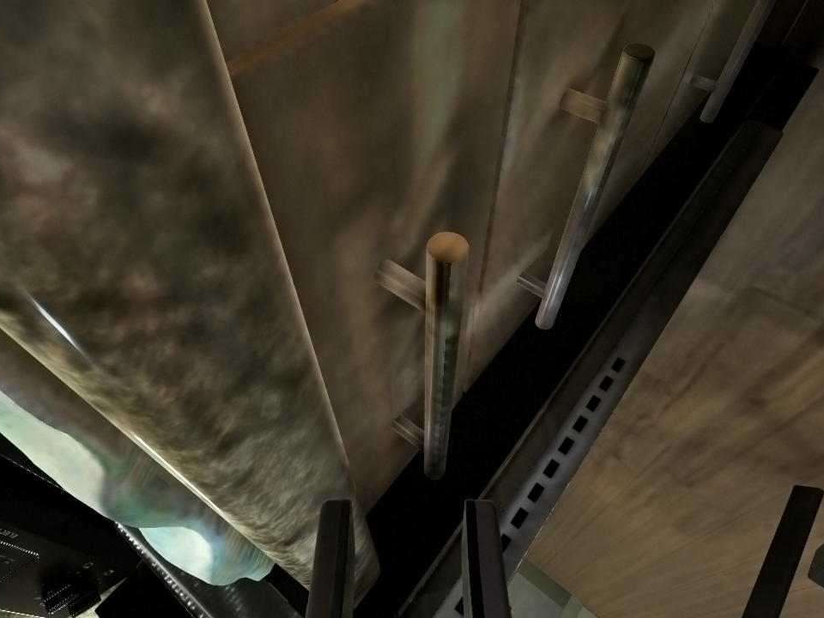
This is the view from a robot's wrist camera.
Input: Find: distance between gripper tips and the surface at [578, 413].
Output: about 301mm
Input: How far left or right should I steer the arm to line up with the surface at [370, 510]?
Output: 23mm to the left
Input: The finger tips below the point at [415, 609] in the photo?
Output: no
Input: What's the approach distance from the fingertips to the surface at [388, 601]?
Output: about 83mm
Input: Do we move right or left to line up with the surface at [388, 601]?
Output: left
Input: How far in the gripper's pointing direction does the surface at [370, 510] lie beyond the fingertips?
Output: about 127mm
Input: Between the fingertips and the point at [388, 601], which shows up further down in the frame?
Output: the point at [388, 601]
